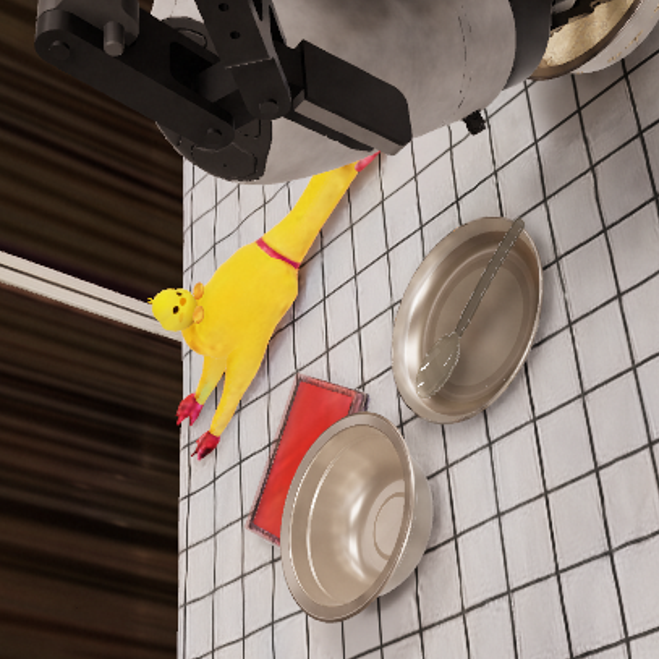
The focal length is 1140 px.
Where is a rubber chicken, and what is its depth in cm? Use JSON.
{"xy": [271, 280], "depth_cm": 88.3}
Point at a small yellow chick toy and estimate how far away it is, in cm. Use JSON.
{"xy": [170, 310], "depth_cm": 88.4}
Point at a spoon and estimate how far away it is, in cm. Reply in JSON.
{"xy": [446, 358], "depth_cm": 75.0}
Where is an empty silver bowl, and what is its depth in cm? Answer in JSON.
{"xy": [332, 520], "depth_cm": 77.0}
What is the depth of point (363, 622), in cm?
74.0
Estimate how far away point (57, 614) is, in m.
1.106
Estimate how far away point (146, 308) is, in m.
1.368
